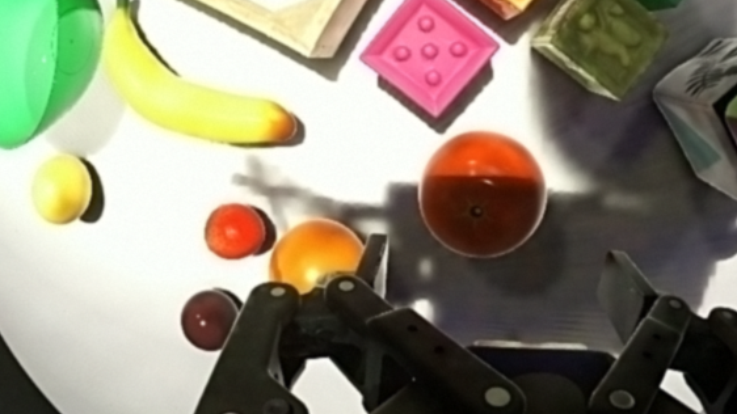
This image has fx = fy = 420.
Compute the norm of the vector from the dark red fruit @ <467, 212> to the yellow-green building block @ <596, 46>. I need it in centimeters.
My estimate is 11.6 centimetres.

Is the dark red fruit @ <467, 212> small enough across to fit a 14 centimetres opening? Answer yes or no.
yes

How far from the camera would you say the dark red fruit @ <467, 212> is (centimeters)?
22.1 centimetres or so.

